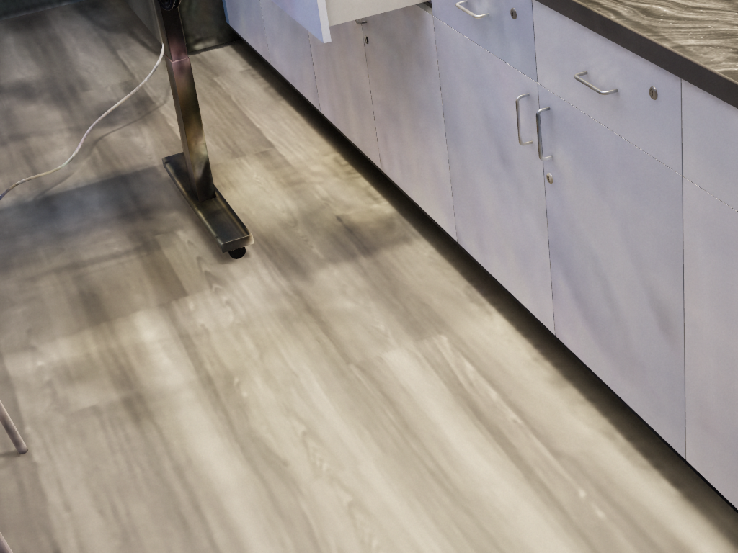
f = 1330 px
- the point at (230,277) rearward offset from the point at (31,519): 0.75 metres
- range to the point at (698,1): 2.17 metres
- camera range to the cupboard door at (490,221): 2.95 metres
- the point at (509,517) depth value: 2.46 metres
